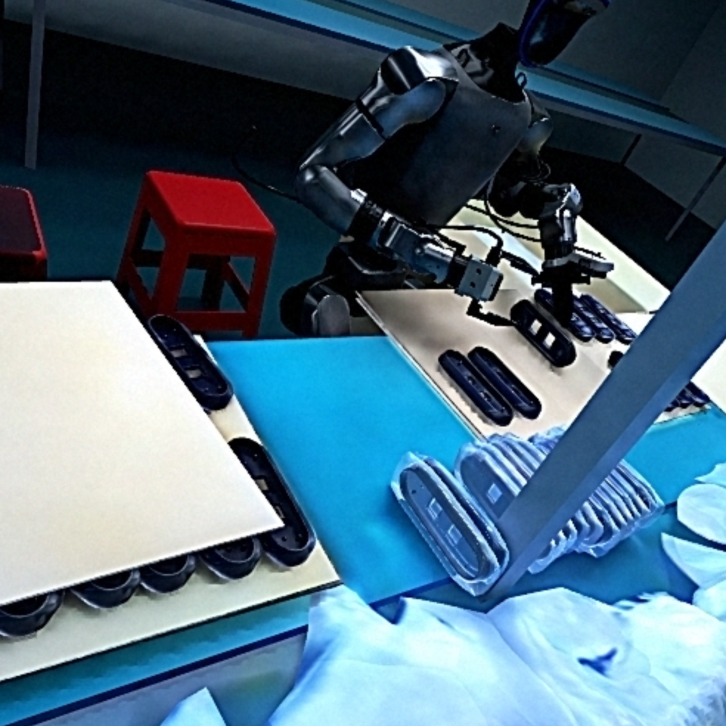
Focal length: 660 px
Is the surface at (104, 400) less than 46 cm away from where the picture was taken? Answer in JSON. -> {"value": false}
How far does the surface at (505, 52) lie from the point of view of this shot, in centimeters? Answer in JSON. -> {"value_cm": 97.6}
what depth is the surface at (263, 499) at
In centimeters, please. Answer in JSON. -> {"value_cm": 62.0}
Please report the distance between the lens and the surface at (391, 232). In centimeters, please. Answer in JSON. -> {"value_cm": 98.8}
